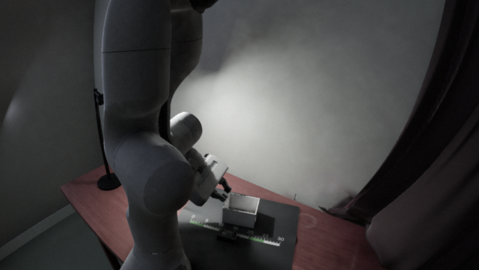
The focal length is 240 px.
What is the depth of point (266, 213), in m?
0.825
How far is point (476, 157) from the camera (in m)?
0.473
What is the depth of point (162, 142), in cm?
34.8
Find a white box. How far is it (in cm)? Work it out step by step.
Pixel: (246, 209)
Opposite edges: (223, 206), (257, 213)
Span in pixels = sqrt((257 - 223)^2 + (213 - 206)^2) = 35 px
Actual span ≈ 11.4 cm
Depth = focal length * actual span / span in pixels = 240 * 11.4 / 35 = 78.2 cm
